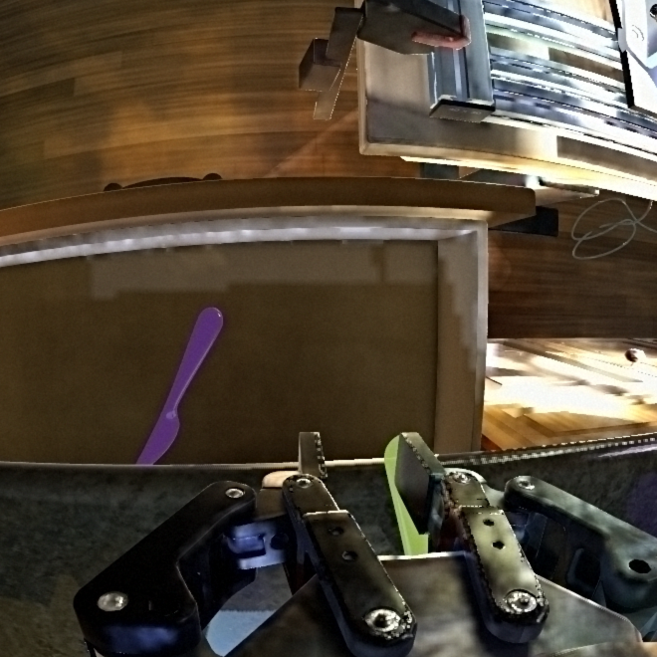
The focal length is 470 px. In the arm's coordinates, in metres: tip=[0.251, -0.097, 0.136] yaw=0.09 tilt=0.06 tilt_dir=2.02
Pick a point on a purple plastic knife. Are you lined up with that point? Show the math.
Purple plastic knife: pixel (208, 326)
Where the gripper would land: (317, 355)
Error right in the image: about -0.092 m
Error up in the image: about 0.024 m
Image right, in the arm's axes = (cos(yaw), sin(yaw)) = (cos(0.09), sin(0.09)) = (0.996, 0.090)
Image up, in the arm's axes = (-sin(yaw), cos(yaw)) = (-0.090, 0.996)
Move = error right * image right + error up * image up = -0.092 * (0.996, 0.090) + 0.024 * (-0.090, 0.996) = (-0.094, 0.016) m
Target = tip + move = (0.251, -0.097) + (-0.094, 0.016) = (0.157, -0.081) m
Length of the move = sqrt((-0.094)^2 + 0.016^2) = 0.095 m
Lined up (within 0.02 m)? 0.095 >= 0.02, so no
